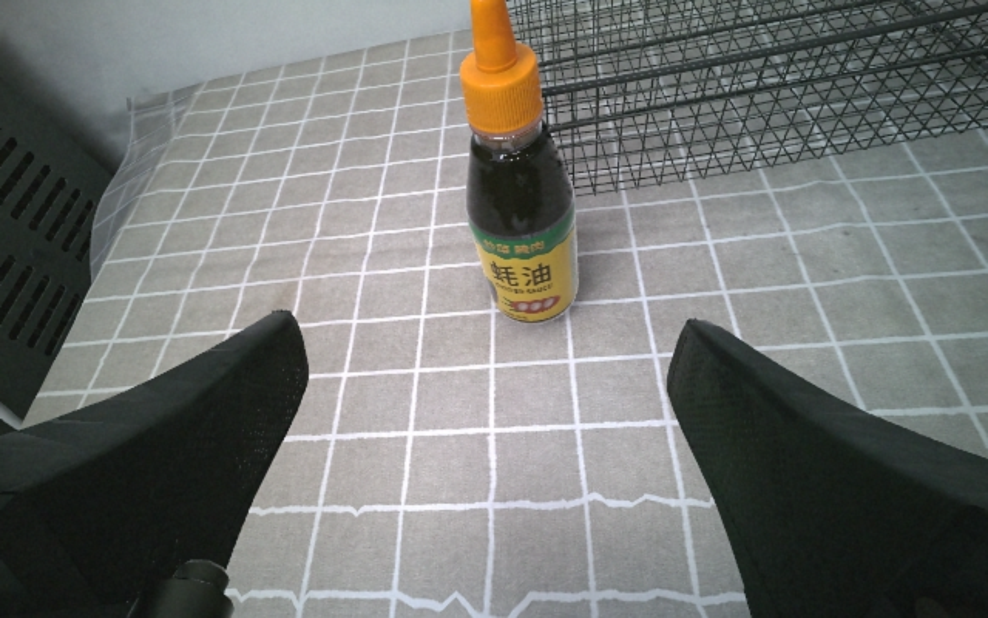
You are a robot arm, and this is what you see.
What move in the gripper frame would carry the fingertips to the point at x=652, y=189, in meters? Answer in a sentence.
In the end effector's own frame, reaching the point at x=652, y=189 takes a move of 0.117 meters to the right, 0.025 meters down and 0.233 meters forward.
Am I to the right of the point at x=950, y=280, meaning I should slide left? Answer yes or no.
no
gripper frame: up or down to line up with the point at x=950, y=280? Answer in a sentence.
For pointing at the point at x=950, y=280, the required vertical shift in the end effector's frame is down.
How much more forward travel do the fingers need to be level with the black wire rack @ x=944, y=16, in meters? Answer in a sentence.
Along the tool axis, the black wire rack @ x=944, y=16 sits beyond the tool tip by 0.137 meters.
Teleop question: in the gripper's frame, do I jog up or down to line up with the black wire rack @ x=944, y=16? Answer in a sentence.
In the tool frame, the vertical direction toward the black wire rack @ x=944, y=16 is up.
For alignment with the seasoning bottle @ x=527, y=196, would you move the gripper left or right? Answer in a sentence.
In this image, the seasoning bottle @ x=527, y=196 sits on the gripper's right.
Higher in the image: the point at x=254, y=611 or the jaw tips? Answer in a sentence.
The jaw tips are higher in the image.
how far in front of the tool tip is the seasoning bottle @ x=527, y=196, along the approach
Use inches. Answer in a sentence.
The approach depth from the fingertips to the seasoning bottle @ x=527, y=196 is about 4.0 inches.
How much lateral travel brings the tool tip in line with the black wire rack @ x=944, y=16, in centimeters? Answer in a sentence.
Relative to the jaws, the side-to-side position of the black wire rack @ x=944, y=16 is 19.6 centimeters to the right.
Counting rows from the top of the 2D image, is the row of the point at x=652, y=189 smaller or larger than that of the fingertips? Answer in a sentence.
The row number is smaller for the point at x=652, y=189.
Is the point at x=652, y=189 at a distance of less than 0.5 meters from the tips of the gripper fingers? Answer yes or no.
yes
